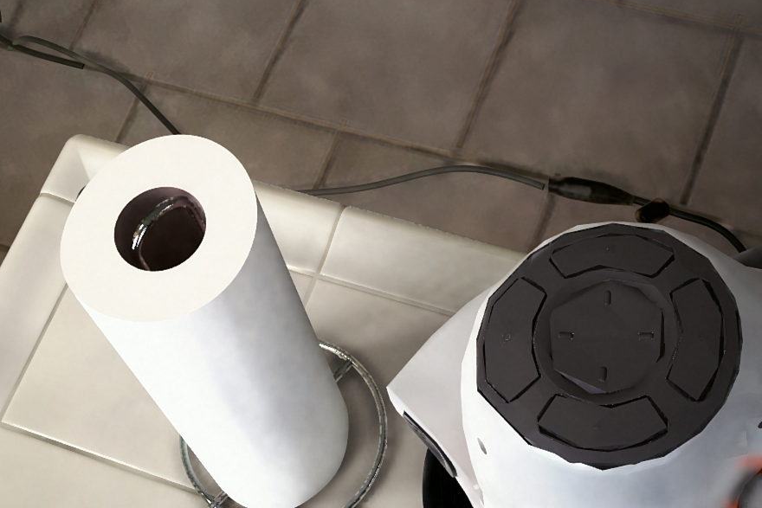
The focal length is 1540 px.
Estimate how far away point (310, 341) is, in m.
0.794
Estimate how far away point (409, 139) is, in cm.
209.9
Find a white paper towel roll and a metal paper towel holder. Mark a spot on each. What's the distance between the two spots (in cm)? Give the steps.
White paper towel roll: pixel (184, 331), depth ≈ 67.0 cm
Metal paper towel holder: pixel (373, 388), depth ≈ 92.0 cm
Difference in the image plane ≈ 10.9 cm
Depth difference = 92.0 − 67.0 = 25.0 cm
Total distance = √(difference in the image plane² + depth difference²) = √(10.9² + 25.0²) = 27.3 cm
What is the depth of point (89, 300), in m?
0.669
